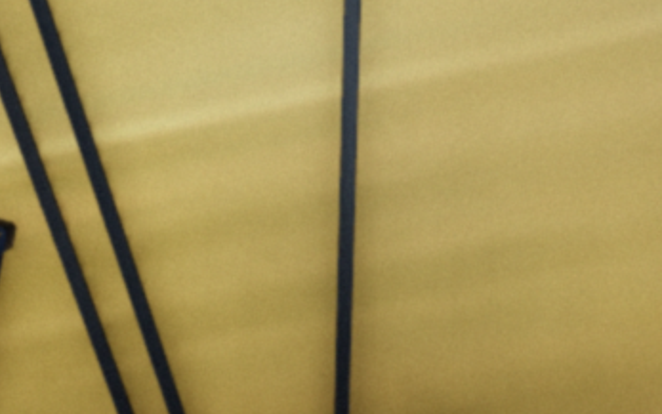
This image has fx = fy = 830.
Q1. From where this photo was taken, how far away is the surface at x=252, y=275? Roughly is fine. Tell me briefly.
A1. It's 0.16m away.

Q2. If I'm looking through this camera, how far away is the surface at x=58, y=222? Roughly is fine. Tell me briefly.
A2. Close to 0.16m.

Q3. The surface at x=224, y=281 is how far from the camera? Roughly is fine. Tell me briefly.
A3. 0.16m or so.

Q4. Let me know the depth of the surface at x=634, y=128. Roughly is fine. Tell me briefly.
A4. Its depth is about 0.14m.

